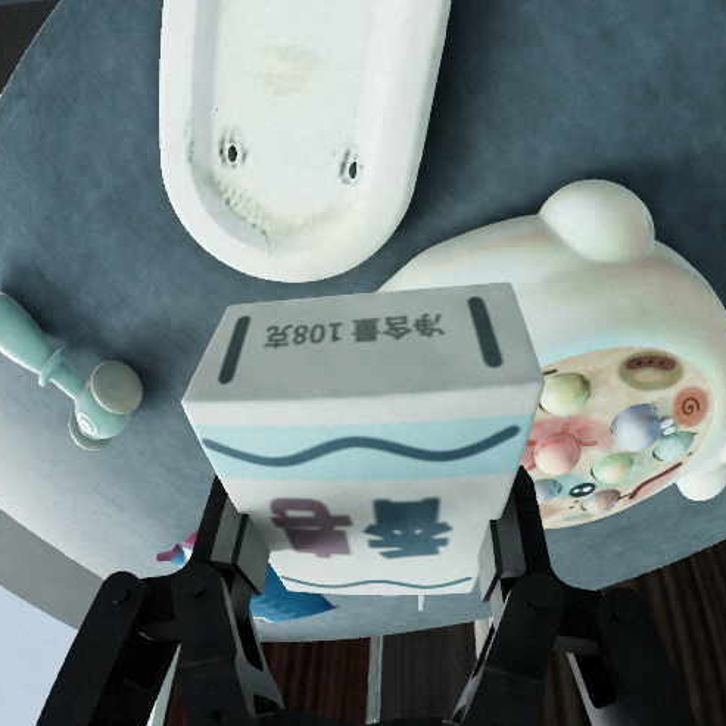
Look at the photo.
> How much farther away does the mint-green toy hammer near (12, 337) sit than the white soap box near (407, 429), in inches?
5.7 in
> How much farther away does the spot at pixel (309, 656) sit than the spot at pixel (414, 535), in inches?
29.5 in
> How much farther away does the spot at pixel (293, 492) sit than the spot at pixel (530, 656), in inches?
0.8 in
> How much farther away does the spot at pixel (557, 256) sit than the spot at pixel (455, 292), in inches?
2.6 in
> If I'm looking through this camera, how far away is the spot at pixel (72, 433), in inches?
10.3 in
